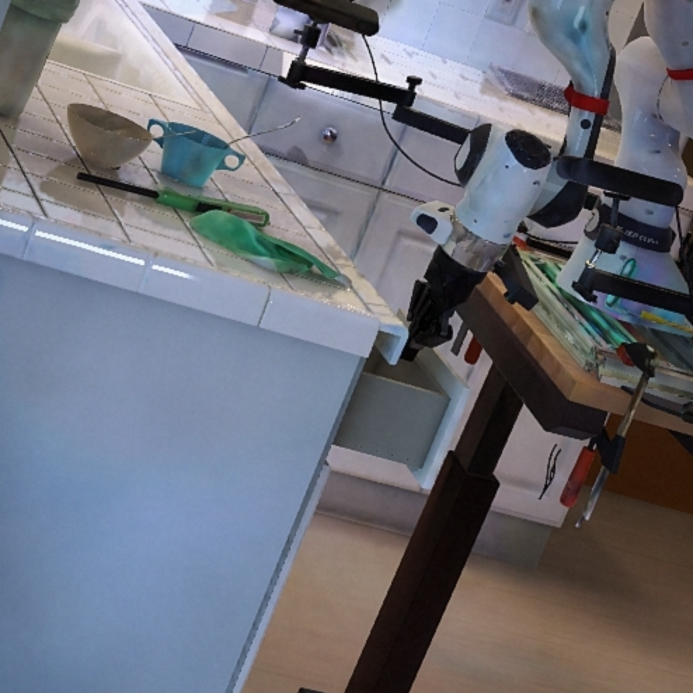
please estimate depth for the green lighter @ x=162, y=197
Answer in m. Roughly 3.39 m from the viewpoint.
please estimate depth for the green cloth @ x=247, y=240
Answer in m. Roughly 3.30 m from the viewpoint.
please estimate depth for point x=65, y=291
Answer in m. Roughly 3.13 m from the viewpoint.
please estimate depth for the blue cup @ x=184, y=155
Answer in m. Roughly 3.54 m from the viewpoint.
please estimate depth for the bowl @ x=119, y=146
Answer in m. Roughly 3.42 m from the viewpoint.
please estimate depth for point x=126, y=213
Answer in m. Roughly 3.28 m from the viewpoint.
Give me the direct distance from the green lighter @ x=162, y=197 to the blue cup @ x=184, y=155. Answer in m. Roughly 0.16 m.
